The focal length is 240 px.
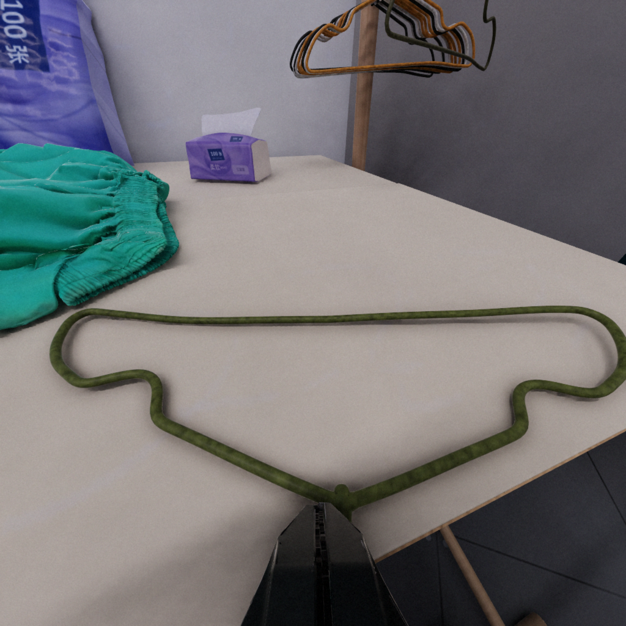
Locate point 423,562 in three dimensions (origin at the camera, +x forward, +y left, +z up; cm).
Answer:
(60.3, -28.1, -63.3)

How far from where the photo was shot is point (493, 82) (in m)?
0.54

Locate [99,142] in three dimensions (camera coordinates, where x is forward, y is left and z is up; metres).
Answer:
(0.423, 0.379, 0.304)

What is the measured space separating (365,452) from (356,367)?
3.8 cm

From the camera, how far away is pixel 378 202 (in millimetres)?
332

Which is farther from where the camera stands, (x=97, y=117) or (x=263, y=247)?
(x=97, y=117)

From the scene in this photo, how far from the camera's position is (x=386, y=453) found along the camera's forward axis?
8.6cm

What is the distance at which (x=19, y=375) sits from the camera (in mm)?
112

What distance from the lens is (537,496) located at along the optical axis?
2.324ft

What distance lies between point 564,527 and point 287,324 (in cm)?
105.1

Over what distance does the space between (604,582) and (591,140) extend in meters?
1.04

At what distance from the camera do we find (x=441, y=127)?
0.61 metres

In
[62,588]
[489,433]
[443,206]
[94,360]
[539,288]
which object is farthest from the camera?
[443,206]

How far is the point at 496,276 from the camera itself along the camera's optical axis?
0.18 m

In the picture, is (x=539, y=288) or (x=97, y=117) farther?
(x=97, y=117)

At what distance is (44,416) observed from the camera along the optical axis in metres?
0.10

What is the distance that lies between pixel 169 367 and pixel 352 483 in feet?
0.31

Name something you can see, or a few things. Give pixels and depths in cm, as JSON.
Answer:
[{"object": "small purple tissue pack", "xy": [213, 161], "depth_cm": 40.4}, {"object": "wooden clothes rack", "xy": [364, 106], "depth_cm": 50.9}, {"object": "olive green hanger", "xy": [375, 492], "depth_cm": 7.3}, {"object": "orange hanger", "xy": [363, 3], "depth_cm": 35.7}]
